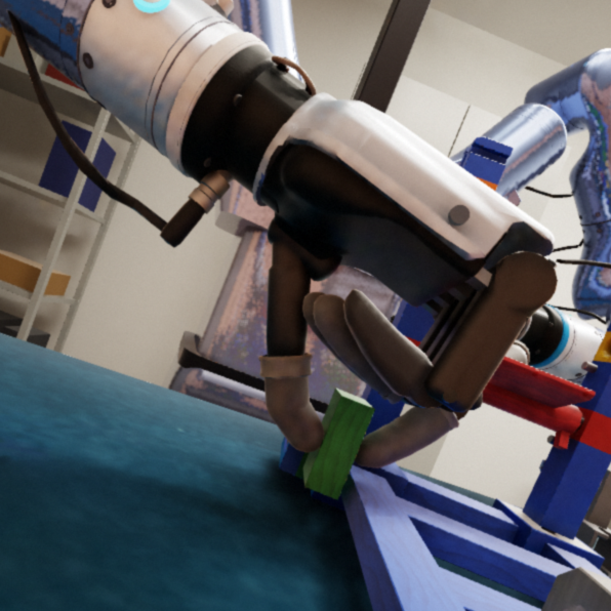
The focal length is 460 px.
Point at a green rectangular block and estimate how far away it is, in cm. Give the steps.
Position in the image: (329, 472)
Opposite edges: (317, 492), (356, 395)
Size in the image = sqrt((356 - 317)**2 + (492 - 395)**2) = 105 px
Physical size ~ 4.6 cm
Depth = focal length * physical size / size in the image = 460 * 4.6 / 105 = 20.2 cm
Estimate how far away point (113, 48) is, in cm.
17.1
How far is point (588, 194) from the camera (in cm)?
58.8
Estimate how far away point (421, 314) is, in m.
0.252
